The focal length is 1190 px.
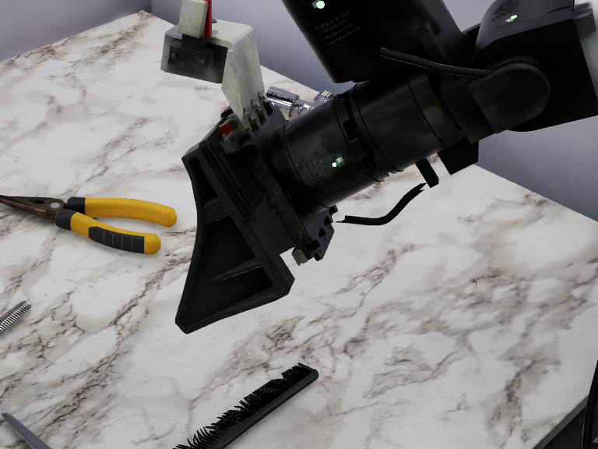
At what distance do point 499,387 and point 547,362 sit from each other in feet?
0.170

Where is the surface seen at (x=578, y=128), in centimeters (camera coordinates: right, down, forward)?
(25.8, -8.9, 110.4)

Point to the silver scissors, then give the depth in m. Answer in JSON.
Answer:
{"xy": [20, 431], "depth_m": 0.797}

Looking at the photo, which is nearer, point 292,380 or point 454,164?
point 454,164

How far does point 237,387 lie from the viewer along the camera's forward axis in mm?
857

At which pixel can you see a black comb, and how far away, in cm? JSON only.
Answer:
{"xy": [279, 390], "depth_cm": 85.3}

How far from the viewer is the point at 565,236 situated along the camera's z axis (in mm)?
1049

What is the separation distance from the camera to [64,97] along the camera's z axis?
3.913 ft

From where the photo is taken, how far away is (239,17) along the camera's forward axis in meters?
1.334

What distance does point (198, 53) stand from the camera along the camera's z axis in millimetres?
686

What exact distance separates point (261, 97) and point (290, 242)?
10.2 cm

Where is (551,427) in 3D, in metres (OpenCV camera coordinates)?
(0.179, 0.144, 0.846)

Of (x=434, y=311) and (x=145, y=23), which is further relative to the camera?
(x=145, y=23)

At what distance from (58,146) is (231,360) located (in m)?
0.340

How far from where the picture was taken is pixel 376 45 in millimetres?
650

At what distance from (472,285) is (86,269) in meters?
0.314

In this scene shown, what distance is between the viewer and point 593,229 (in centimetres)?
106.1

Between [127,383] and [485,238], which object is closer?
[127,383]

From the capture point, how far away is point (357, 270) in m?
0.985
